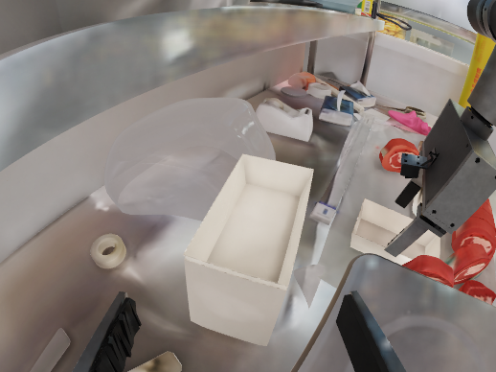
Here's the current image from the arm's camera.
Follow the gripper's pointing line: does it get within 0.01 m of the white box at <258, 197>?
(A) Yes
(B) No
Answer: B
how far is point <471, 124> away from the gripper tips
(A) 0.396 m
(B) 0.277 m
Answer: B
Which way should the end effector shift to line up with point <409, 239>, left or right?
(A) left
(B) right
Answer: B
Need to know: does aligning with point <323, 270> require a leftward move of the jaws?
(A) Yes
(B) No
Answer: B
